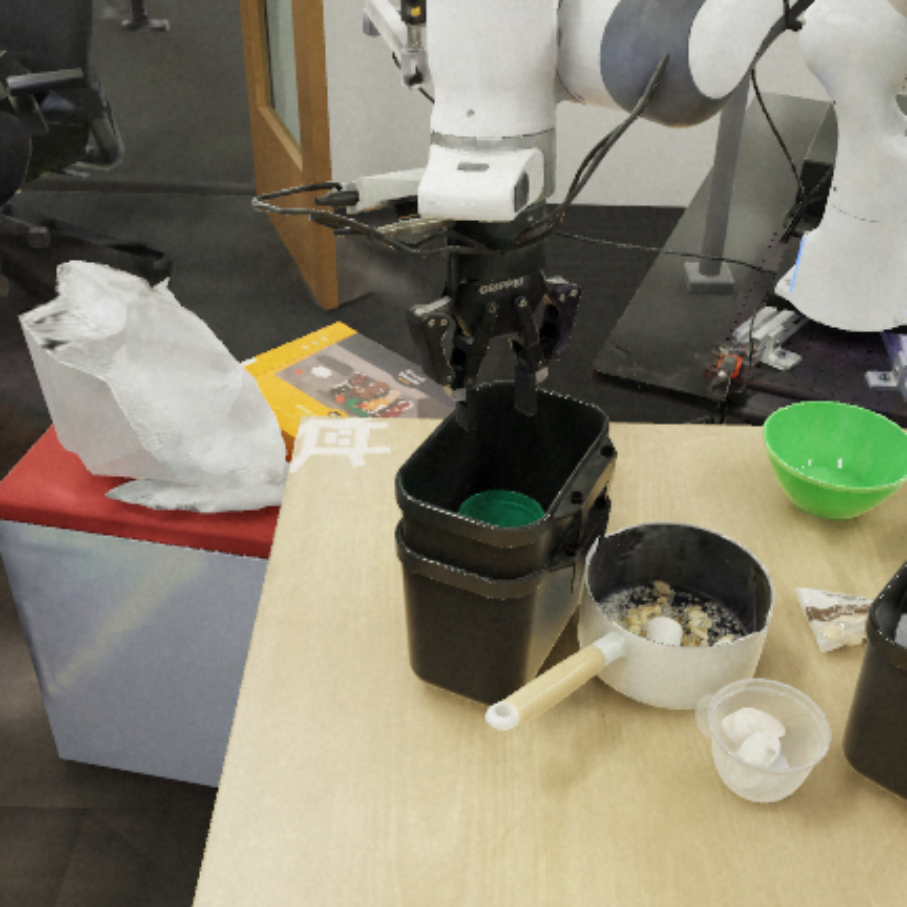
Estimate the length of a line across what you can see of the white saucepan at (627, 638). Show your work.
Real size ≈ 15.5 cm
Edges: (616, 531), (634, 698)
Size in pixels = √((634 − 616)² + (698 − 531)²) = 168 px
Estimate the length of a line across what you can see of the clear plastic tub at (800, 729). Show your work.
Real size ≈ 9.3 cm
Edges: (739, 680), (795, 791)
Size in pixels = √((795 − 739)² + (791 − 680)²) = 124 px
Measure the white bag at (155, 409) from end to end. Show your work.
Real size ≈ 34.8 cm
Edges: (53, 294), (246, 510)
Size in pixels = √((246 − 53)² + (510 − 294)²) = 290 px
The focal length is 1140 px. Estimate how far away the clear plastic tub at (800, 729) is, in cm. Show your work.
Depth = focal length × real size / size in pixels = 1140 × 9.3 / 124 = 85.5 cm
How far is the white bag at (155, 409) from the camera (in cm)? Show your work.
Depth = focal length × real size / size in pixels = 1140 × 34.8 / 290 = 136.8 cm
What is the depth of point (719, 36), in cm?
71.0
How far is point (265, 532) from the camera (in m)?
1.446
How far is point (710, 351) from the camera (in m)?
1.513
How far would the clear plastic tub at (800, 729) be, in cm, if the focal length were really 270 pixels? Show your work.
Depth = focal length × real size / size in pixels = 270 × 9.3 / 124 = 20.2 cm
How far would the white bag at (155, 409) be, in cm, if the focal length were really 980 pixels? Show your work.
Depth = focal length × real size / size in pixels = 980 × 34.8 / 290 = 117.6 cm
